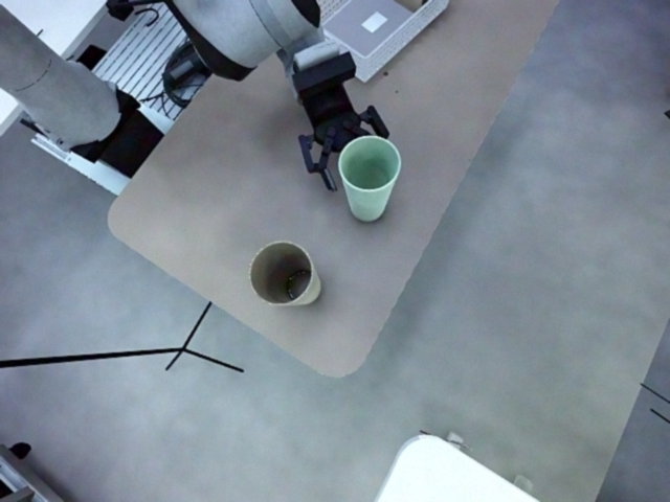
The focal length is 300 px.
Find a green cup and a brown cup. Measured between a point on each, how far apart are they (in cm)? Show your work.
Green cup: at (377, 169), depth ≈ 50.9 cm
Brown cup: at (289, 274), depth ≈ 54.4 cm
Difference across the image ≈ 23.7 cm
Depth difference = 54.4 − 50.9 = 3.5 cm
Distance = √(difference across the image² + depth difference²) = √(23.7² + 3.5²) = 24.0 cm
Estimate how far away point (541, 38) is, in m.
1.709
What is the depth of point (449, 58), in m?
0.644
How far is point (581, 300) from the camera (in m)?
1.365
